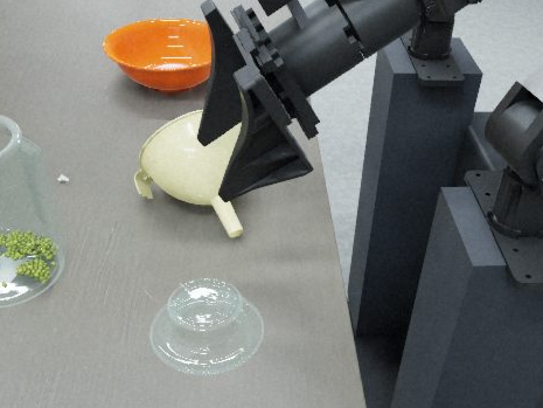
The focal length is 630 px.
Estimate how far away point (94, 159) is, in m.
0.749
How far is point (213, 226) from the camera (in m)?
0.666
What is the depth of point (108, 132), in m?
0.796
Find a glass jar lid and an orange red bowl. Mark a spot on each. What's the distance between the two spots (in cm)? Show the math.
Glass jar lid: pixel (200, 330), depth ~ 49.3 cm
Orange red bowl: pixel (162, 57), depth ~ 93.1 cm
Difference in the image plane ~ 38.6 cm
Depth difference = 93.1 - 49.3 = 43.8 cm
Distance = sqrt(difference in the image plane**2 + depth difference**2) = sqrt(38.6**2 + 43.8**2) = 58.4 cm
